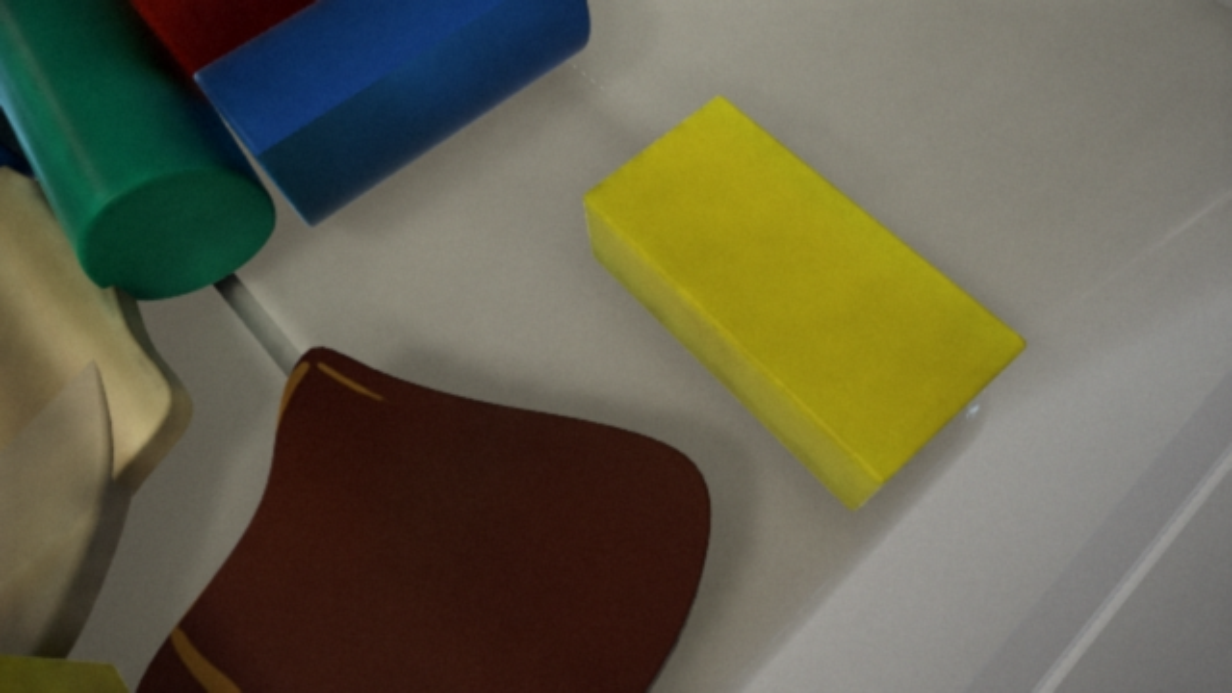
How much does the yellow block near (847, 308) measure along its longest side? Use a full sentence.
The longest measurement of the yellow block near (847, 308) is around 5.8 centimetres.

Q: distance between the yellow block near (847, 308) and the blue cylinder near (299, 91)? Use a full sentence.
The vector from the yellow block near (847, 308) to the blue cylinder near (299, 91) has a length of 8.6 centimetres.

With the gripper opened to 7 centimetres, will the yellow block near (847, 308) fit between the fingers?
yes

